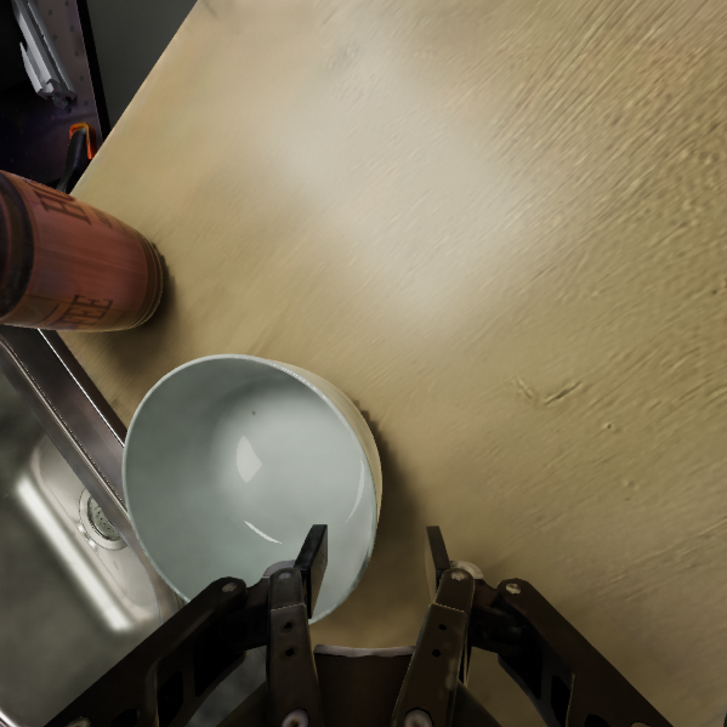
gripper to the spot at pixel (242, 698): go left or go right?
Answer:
left
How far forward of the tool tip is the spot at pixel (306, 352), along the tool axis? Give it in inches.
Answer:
roughly 3.6 in
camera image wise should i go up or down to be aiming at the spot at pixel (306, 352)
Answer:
up
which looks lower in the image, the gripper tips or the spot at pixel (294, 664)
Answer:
the spot at pixel (294, 664)
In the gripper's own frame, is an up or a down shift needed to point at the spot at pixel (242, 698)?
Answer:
down
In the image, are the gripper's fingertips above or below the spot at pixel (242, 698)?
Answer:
above
